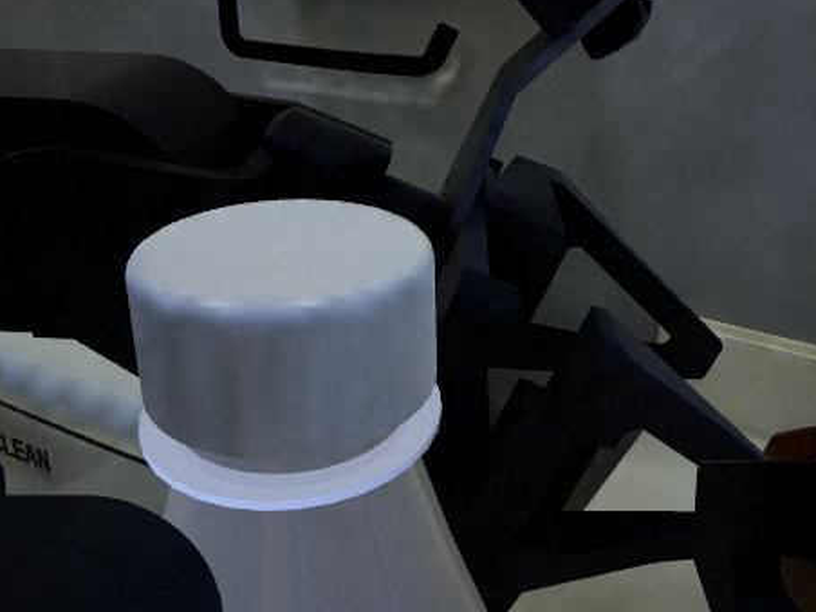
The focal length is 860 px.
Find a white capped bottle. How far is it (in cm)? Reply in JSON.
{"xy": [329, 286], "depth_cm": 7.6}
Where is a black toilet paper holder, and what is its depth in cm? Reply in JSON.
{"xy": [331, 60], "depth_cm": 44.2}
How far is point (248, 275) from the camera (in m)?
0.08
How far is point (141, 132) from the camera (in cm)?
18.1
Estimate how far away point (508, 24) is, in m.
0.43
